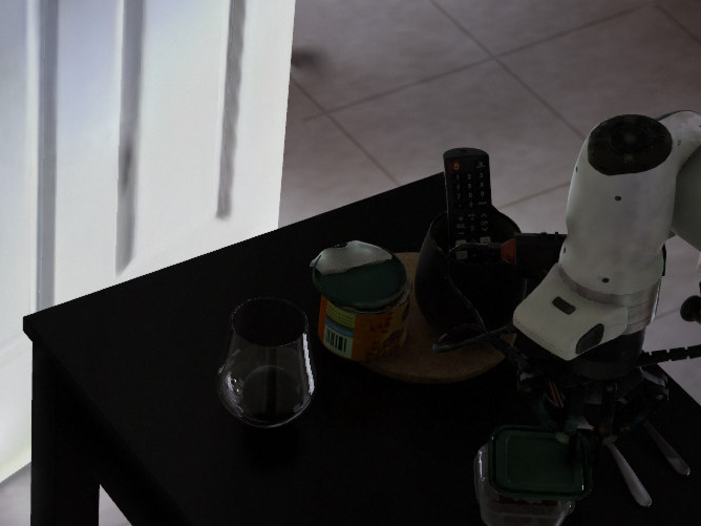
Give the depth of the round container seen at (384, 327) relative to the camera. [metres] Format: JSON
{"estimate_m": 2.7}
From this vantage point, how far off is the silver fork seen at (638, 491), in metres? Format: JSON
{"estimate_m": 2.6}
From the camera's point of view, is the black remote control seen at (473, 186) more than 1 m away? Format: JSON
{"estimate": true}
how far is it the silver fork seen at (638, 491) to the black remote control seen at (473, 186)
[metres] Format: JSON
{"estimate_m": 0.3}
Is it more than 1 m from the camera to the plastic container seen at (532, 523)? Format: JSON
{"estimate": true}
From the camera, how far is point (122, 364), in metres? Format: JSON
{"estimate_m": 2.7}
